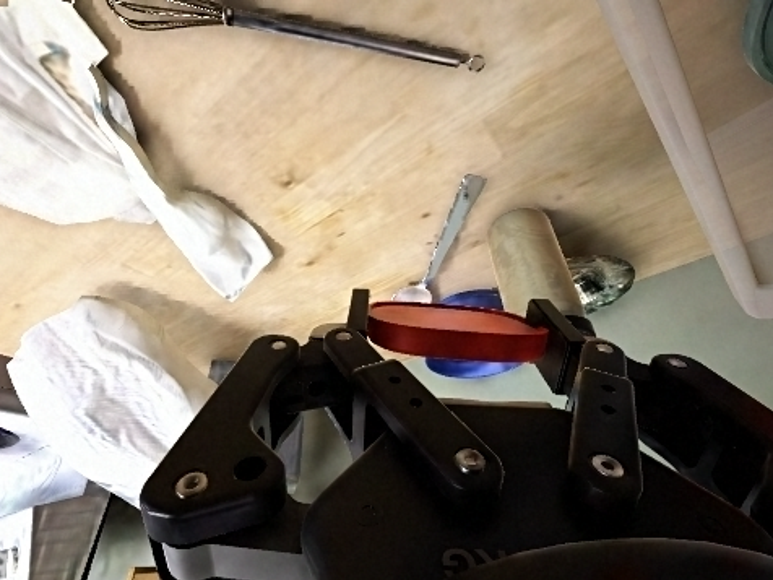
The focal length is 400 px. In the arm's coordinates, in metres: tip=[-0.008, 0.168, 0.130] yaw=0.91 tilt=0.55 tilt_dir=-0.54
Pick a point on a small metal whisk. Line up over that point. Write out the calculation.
Small metal whisk: pixel (362, 41)
Where the gripper would land: (418, 140)
Error right in the picture ≈ -0.033 m
Error up in the picture ≈ 0.058 m
Picture right, in the arm's axes = (cos(yaw), sin(yaw)) = (cos(0.91), sin(0.91)) = (0.614, 0.790)
Picture up, in the arm's axes = (-sin(yaw), cos(yaw)) = (-0.790, 0.614)
Move = error right · picture right + error up · picture up = -0.033 · (0.614, 0.790) + 0.058 · (-0.790, 0.614) = (-0.066, 0.010) m
New position = tip + move = (-0.008, 0.168) + (-0.066, 0.010) = (-0.074, 0.178) m
Distance to move = √((-0.066)² + 0.010²) = 0.067 m
Lined up before moving (within 0.02 m)? 0.067 ≥ 0.02, so no
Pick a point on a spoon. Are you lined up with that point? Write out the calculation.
Spoon: pixel (476, 186)
Where the gripper would land: (418, 140)
Error right in the picture ≈ 0.043 m
Error up in the picture ≈ -0.032 m
Picture right, in the arm's axes = (cos(yaw), sin(yaw)) = (cos(0.91), sin(0.91)) = (0.614, 0.790)
Picture up, in the arm's axes = (-sin(yaw), cos(yaw)) = (-0.790, 0.614)
Move = error right · picture right + error up · picture up = 0.043 · (0.614, 0.790) + (-0.032) · (-0.790, 0.614) = (0.052, 0.014) m
New position = tip + move = (-0.008, 0.168) + (0.052, 0.014) = (0.044, 0.182) m
Distance to move = √(0.052² + 0.014²) = 0.054 m
Lined up (within 0.02 m)? 0.054 ≥ 0.02, so no
